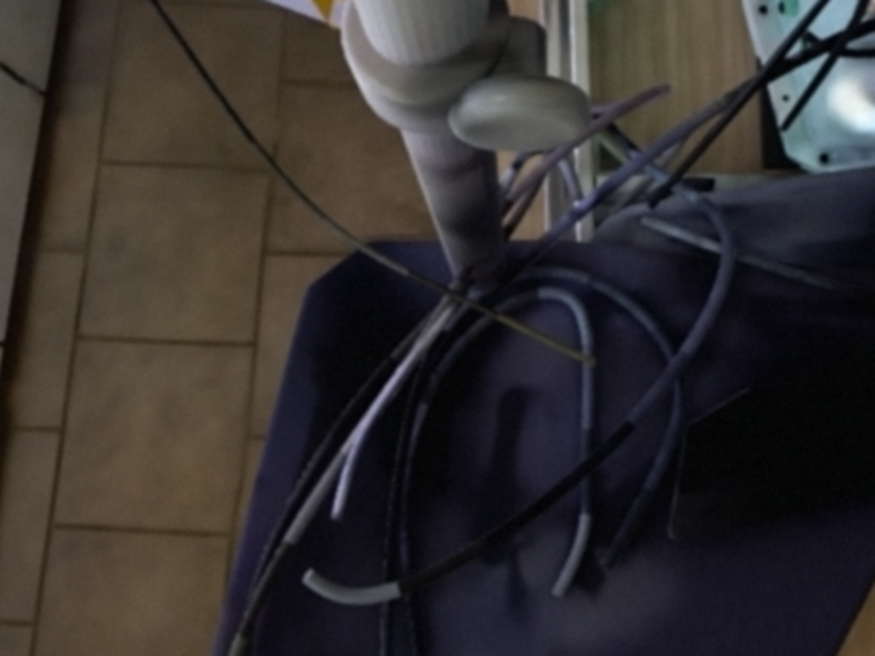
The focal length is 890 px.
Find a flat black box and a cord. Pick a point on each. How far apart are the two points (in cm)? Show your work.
Flat black box: pixel (734, 461), depth ≈ 60.1 cm
Cord: pixel (580, 475), depth ≈ 57.7 cm
Difference in the image plane ≈ 10.7 cm
Depth difference = 60.1 - 57.7 = 2.4 cm
Total distance = √(difference in the image plane² + depth difference²) = √(10.7² + 2.4²) = 11.0 cm
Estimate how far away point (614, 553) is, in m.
0.590
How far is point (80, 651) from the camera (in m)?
1.456
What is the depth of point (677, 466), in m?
0.624
